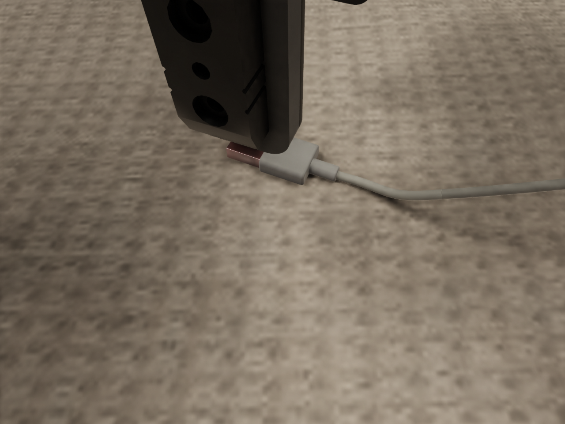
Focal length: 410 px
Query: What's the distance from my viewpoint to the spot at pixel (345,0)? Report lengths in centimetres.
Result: 11.0cm
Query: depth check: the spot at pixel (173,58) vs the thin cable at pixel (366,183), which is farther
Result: the thin cable at pixel (366,183)
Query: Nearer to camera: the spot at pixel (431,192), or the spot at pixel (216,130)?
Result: the spot at pixel (216,130)
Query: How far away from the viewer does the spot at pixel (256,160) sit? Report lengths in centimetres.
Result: 13.2cm
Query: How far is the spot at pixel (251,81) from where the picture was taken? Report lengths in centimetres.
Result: 6.2cm
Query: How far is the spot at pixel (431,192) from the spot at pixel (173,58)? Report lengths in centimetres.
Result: 8.3cm
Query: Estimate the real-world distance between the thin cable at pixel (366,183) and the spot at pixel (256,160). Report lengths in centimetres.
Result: 3.5cm
